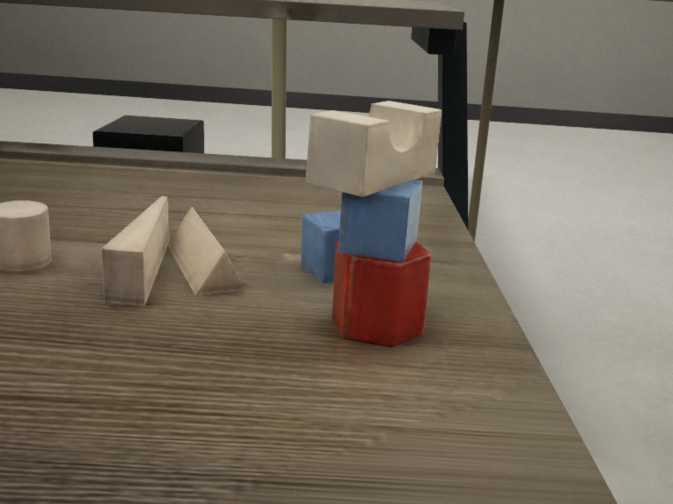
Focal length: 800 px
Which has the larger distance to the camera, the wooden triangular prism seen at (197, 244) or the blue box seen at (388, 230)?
wooden triangular prism

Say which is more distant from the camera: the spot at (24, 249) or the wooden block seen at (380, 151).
spot at (24, 249)

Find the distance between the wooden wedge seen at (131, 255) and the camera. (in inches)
14.4

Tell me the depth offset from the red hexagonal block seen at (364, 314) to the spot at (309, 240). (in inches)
3.0

